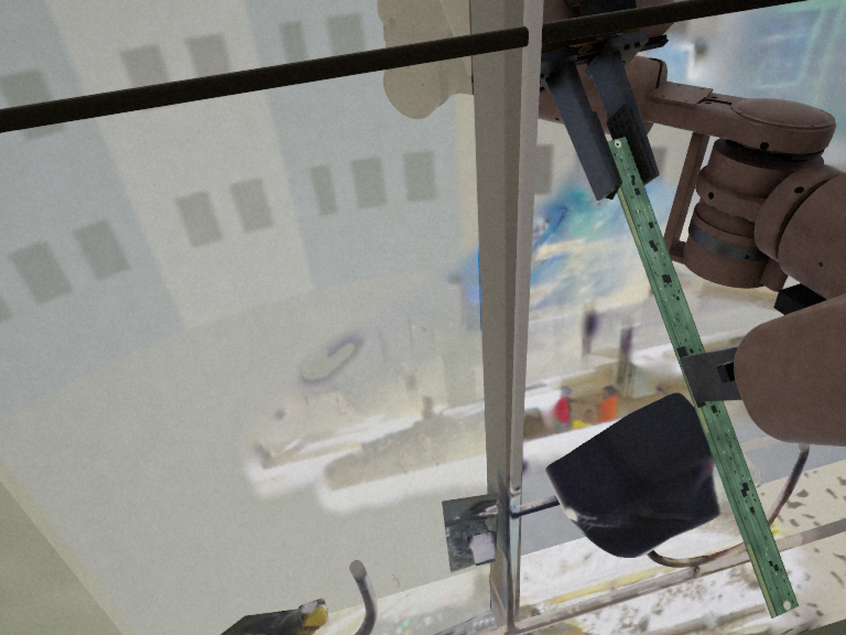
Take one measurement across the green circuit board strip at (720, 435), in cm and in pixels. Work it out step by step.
Physical size: about 30.5 cm
Endpoints: (613, 140), (785, 612)
Apparent size = sqrt((785 - 613)^2 + (612 - 140)^2) = 502 px
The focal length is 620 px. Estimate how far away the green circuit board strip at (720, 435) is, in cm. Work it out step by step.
Distance from the camera = focal length * physical size / apparent size = 620 * 30.5 / 502 = 37.7 cm
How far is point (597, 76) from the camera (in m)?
0.413
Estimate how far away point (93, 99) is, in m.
0.242
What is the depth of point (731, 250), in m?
0.551
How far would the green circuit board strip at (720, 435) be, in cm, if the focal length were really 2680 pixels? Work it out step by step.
Distance from the camera = focal length * physical size / apparent size = 2680 * 30.5 / 502 = 162.8 cm
